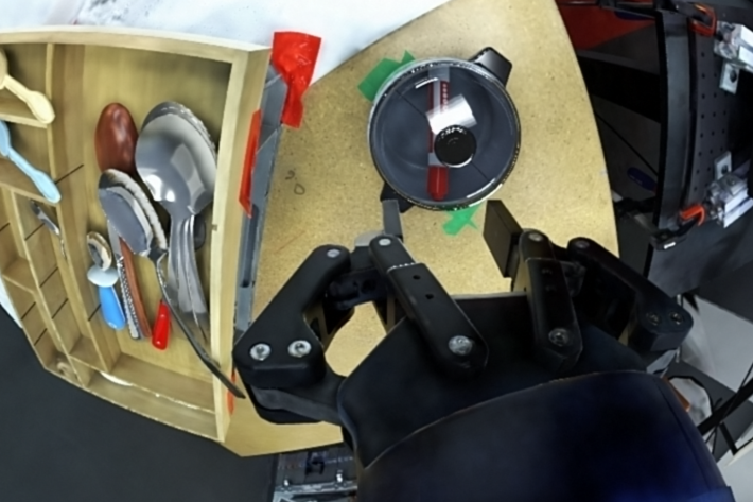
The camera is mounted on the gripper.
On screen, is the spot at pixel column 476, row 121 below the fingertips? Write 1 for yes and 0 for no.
0

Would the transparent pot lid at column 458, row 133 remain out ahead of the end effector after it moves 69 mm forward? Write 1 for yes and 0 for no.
1

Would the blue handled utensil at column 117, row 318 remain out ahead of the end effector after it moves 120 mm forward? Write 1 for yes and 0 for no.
0

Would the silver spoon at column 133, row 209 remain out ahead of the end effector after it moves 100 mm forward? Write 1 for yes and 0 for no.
0

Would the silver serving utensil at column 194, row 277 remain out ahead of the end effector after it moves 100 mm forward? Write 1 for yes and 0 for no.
0

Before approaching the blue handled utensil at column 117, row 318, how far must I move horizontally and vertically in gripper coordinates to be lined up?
left 291 mm / down 136 mm

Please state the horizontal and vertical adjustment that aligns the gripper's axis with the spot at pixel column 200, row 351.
left 178 mm / down 138 mm

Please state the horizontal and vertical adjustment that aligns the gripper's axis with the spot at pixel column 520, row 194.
right 127 mm / down 63 mm

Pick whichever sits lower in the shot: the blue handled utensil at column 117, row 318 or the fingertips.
the blue handled utensil at column 117, row 318

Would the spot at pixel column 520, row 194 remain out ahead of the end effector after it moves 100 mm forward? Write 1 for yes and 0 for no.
1

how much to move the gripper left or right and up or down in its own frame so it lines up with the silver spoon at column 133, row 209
left 216 mm / down 17 mm

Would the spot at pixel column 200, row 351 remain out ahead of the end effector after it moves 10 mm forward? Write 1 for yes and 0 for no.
1

